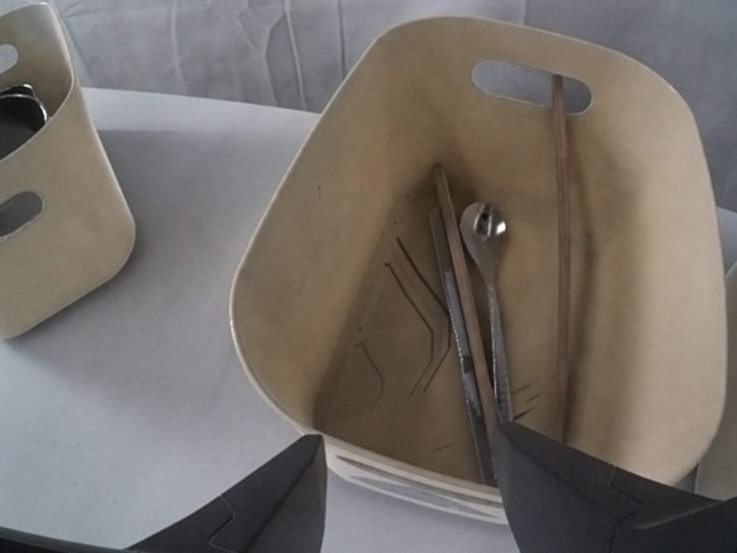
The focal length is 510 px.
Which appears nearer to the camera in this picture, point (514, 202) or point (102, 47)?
point (514, 202)

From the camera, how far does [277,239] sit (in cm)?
19.6

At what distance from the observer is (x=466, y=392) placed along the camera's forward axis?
290 mm

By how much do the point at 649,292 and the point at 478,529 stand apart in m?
0.157

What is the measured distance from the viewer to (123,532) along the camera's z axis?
0.251 metres

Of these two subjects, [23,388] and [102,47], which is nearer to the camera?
[23,388]

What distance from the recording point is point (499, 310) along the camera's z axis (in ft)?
1.060

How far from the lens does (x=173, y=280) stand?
13.64 inches

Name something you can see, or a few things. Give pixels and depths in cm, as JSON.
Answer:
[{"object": "silver spoon", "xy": [484, 226], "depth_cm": 35.4}, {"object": "brown wooden chopstick", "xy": [564, 269], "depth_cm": 27.4}, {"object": "cream bin", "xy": [57, 268], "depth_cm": 29.6}]

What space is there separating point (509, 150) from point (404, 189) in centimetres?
8.1

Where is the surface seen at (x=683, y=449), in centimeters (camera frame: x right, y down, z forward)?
(10.8, 6.0, 14.4)

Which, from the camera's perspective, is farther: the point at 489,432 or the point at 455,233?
the point at 455,233

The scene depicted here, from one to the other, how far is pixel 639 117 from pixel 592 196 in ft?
0.249

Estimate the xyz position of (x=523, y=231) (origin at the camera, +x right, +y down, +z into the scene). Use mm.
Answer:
(113, -33, 358)

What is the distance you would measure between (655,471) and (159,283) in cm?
32.5

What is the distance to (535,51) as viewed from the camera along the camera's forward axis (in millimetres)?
270

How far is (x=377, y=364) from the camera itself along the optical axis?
30.5 cm

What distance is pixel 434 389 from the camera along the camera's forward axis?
0.970ft
